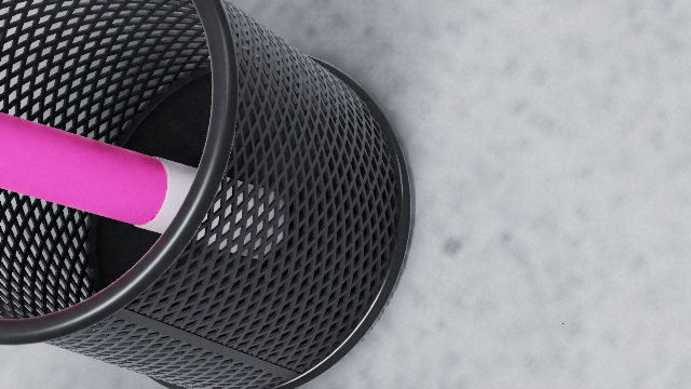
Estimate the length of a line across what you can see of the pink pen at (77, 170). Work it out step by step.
Actual size ≈ 1.5 cm
Edge pixels: (67, 206), (87, 137)
Size in pixels = √((87 − 67)² + (206 − 137)²) = 72 px
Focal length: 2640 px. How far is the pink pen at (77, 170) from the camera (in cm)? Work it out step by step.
Depth = focal length × actual size / size in pixels = 2640 × 1.5 / 72 = 55.0 cm
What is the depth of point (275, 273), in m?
0.554
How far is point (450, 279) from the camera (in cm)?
59.4
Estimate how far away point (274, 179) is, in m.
0.540
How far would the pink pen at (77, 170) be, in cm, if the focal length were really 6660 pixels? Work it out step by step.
Depth = focal length × actual size / size in pixels = 6660 × 1.5 / 72 = 138.8 cm
